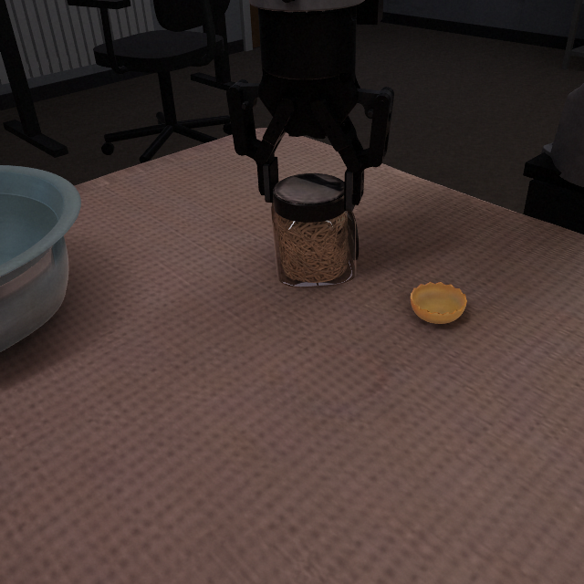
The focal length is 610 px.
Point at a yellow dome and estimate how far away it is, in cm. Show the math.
Pixel: (431, 297)
Endpoints: (410, 302), (466, 302)
Span in the image = 466 − 410 = 56 px
Real span ≈ 4.9 cm
Distance from the camera = focal length × real span ÷ span in the image = 610 × 4.9 ÷ 56 = 53.4 cm
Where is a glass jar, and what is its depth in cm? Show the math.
Pixel: (333, 250)
Endpoints: (273, 245), (358, 245)
Span in the image = 358 − 273 = 85 px
Real span ≈ 7.8 cm
Distance from the camera = focal length × real span ÷ span in the image = 610 × 7.8 ÷ 85 = 56.0 cm
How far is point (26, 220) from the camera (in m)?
0.60
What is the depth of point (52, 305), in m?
0.52
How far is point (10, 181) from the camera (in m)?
0.59
